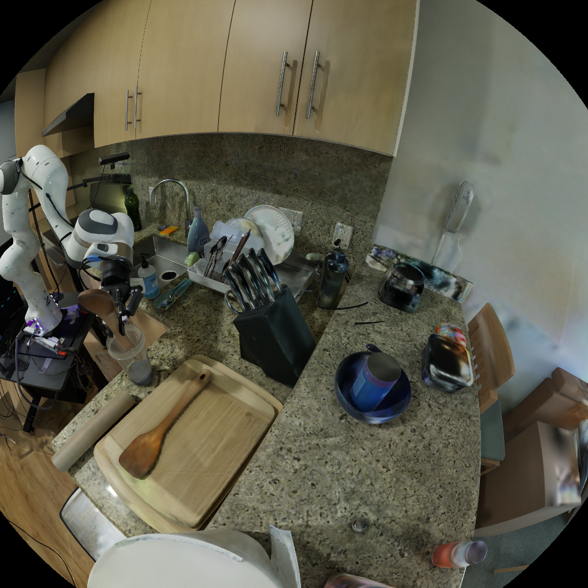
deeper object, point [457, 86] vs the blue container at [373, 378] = point [457, 86]
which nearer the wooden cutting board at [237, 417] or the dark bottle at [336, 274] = wooden cutting board
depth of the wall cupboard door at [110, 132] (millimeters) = 833
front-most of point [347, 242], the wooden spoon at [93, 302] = wooden spoon at [93, 302]
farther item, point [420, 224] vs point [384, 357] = point [420, 224]
